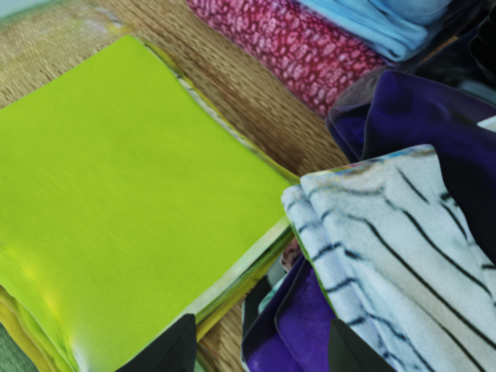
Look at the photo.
Prompt: What 3D move, in the hand's own frame, puts the fingertips on the point at (390, 54)?
Response: Right: 12.3 centimeters, up: 8.0 centimeters and forward: 29.8 centimeters

Prompt: sideways move needed to align with the point at (193, 126)?
Response: Left: 7.5 centimeters

Prompt: How far am I from the point at (94, 184), measured at the fingertips?
Response: 25.8 centimeters

